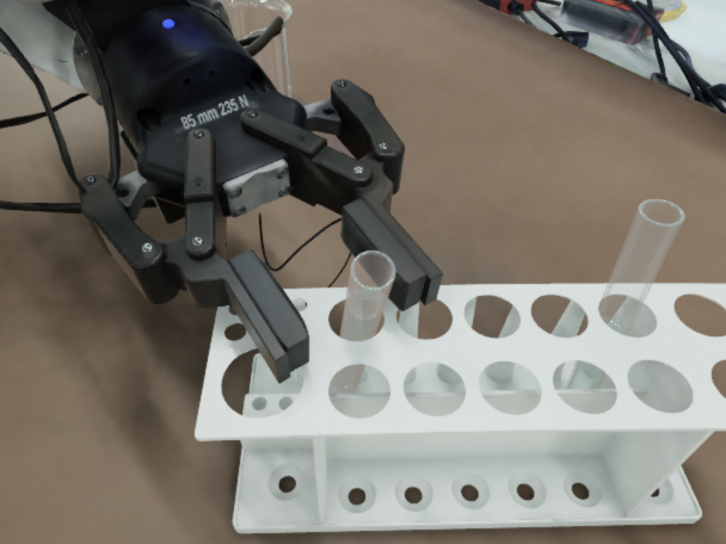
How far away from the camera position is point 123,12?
25.8 centimetres

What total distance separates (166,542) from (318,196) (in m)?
0.179

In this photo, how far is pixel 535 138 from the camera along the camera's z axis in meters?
0.504

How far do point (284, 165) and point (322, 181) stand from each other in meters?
0.018

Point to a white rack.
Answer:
(319,433)

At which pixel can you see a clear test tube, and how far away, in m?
(365, 272), 0.197 m

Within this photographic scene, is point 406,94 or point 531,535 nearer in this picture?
point 531,535

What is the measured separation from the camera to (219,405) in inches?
8.07

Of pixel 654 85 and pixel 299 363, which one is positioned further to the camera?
pixel 654 85

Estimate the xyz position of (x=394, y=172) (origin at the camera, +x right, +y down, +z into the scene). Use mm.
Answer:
(14, -45, 254)

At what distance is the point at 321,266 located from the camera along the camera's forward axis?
1.275 ft

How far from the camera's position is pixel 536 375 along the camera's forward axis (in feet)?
0.706

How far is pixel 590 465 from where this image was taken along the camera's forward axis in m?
0.287

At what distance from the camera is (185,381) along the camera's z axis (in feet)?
1.056

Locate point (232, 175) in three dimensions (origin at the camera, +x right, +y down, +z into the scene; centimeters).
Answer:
(-5.7, -4.1, 23.9)

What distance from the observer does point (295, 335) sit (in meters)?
0.196

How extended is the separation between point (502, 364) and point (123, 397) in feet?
0.703

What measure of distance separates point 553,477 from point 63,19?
12.50 inches
